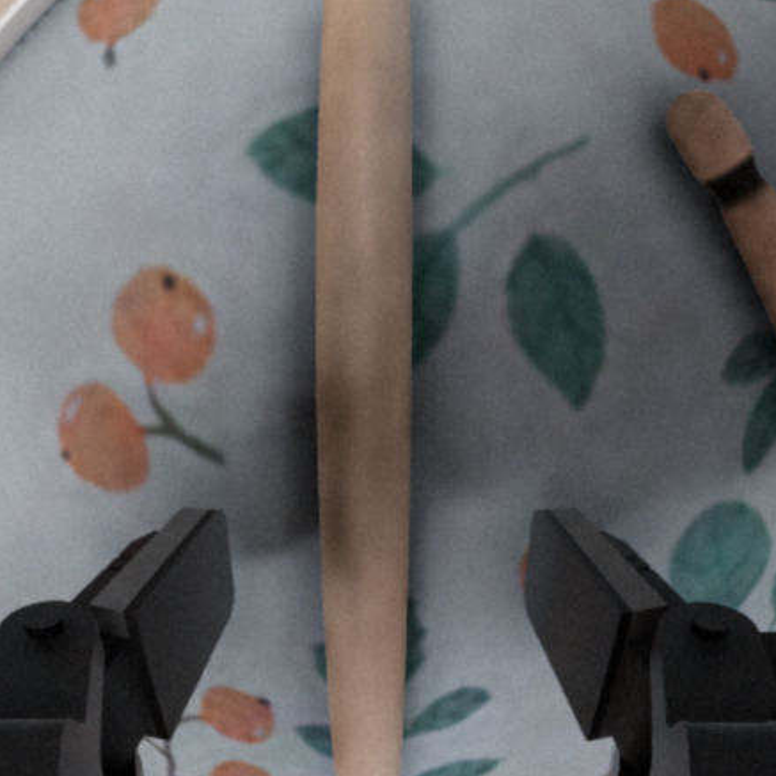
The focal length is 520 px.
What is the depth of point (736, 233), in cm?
8.9
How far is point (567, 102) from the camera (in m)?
0.094
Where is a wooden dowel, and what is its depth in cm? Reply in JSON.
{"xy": [366, 174], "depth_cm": 8.0}
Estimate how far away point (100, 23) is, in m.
0.090
